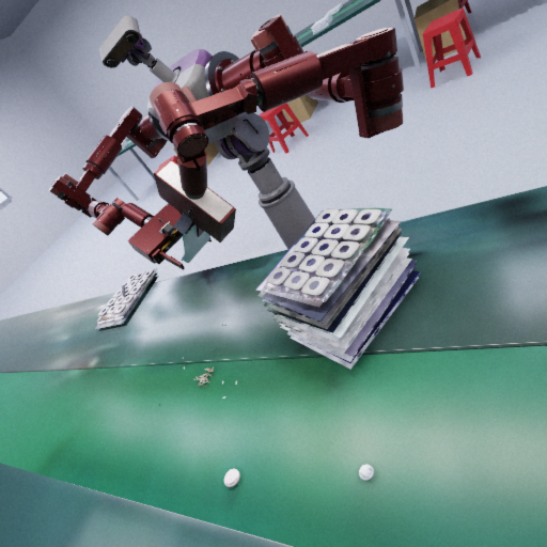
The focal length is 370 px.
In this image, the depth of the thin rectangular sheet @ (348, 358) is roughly 24.2 inches.
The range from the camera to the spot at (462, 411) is 19.4 inches.
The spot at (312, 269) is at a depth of 24.5 inches.
